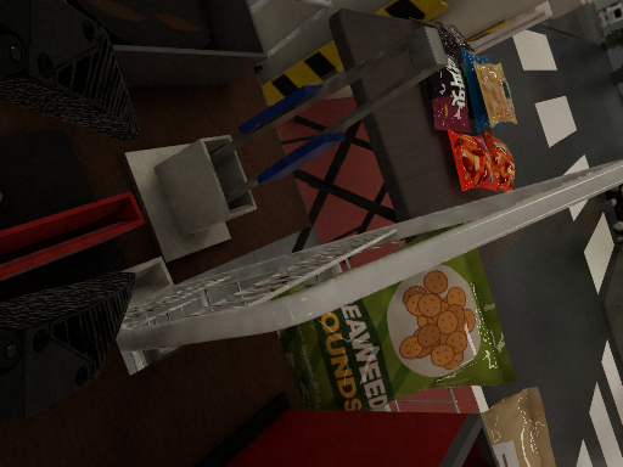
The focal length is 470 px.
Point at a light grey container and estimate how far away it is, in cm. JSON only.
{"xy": [175, 197], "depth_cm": 36.7}
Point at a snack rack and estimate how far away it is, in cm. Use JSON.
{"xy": [533, 208], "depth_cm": 31.8}
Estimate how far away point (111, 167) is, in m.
0.354
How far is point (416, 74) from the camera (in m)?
0.235
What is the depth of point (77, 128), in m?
0.341
